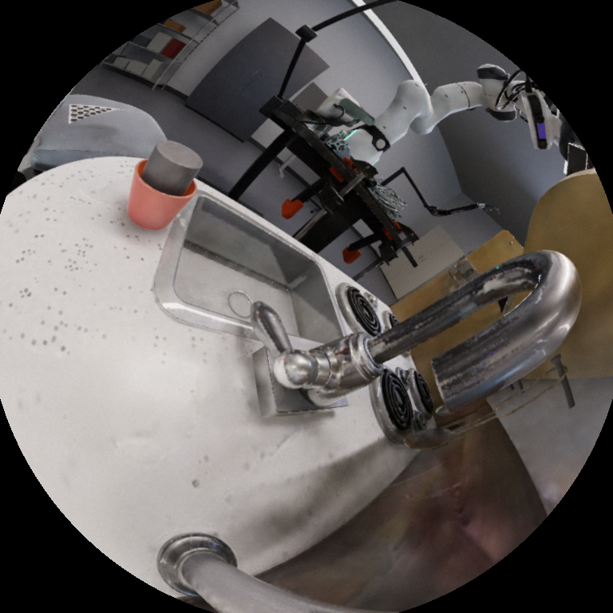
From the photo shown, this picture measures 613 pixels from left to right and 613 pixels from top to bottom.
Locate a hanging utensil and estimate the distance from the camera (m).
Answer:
(425, 437), 0.141 m

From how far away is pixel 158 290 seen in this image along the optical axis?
0.127 meters

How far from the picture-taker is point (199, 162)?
0.131m

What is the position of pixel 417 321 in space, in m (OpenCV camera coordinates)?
(0.068, 0.009, 0.122)

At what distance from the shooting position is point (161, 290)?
0.422 feet

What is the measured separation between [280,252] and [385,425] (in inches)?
11.25

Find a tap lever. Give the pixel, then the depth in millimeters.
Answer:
(263, 322), 146 millimeters

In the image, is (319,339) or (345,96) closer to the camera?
(319,339)

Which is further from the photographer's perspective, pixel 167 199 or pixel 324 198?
pixel 324 198

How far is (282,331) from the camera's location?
143 millimetres

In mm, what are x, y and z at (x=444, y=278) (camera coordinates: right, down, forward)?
(397, -79, 548)

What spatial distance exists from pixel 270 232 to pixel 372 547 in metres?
0.354

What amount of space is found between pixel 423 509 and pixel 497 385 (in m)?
0.155

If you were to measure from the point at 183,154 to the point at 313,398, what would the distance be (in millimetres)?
208

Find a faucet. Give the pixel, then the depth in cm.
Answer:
[535, 333], 3.4 cm

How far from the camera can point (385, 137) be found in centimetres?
53.6

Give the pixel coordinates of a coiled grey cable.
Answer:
(393, 204)

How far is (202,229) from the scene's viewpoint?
255 millimetres

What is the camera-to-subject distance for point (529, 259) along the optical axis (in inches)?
2.42

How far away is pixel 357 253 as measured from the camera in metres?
0.656

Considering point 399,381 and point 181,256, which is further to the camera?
point 399,381
